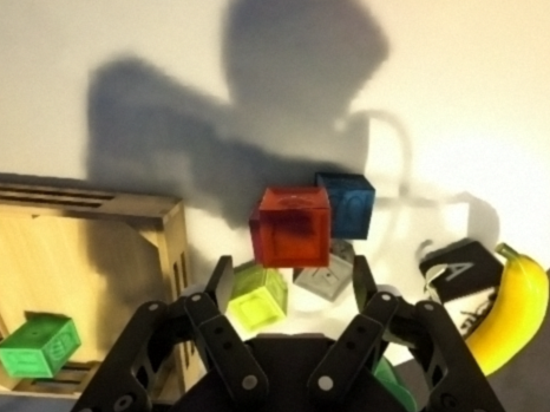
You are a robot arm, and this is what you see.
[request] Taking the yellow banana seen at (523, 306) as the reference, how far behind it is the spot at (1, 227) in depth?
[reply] 13.5 cm
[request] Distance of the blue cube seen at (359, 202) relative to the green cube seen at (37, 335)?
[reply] 44.5 cm
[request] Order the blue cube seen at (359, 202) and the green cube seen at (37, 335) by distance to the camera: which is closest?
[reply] the blue cube
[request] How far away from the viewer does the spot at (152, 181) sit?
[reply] 32.0 cm
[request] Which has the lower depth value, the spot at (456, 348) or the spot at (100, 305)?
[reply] the spot at (456, 348)
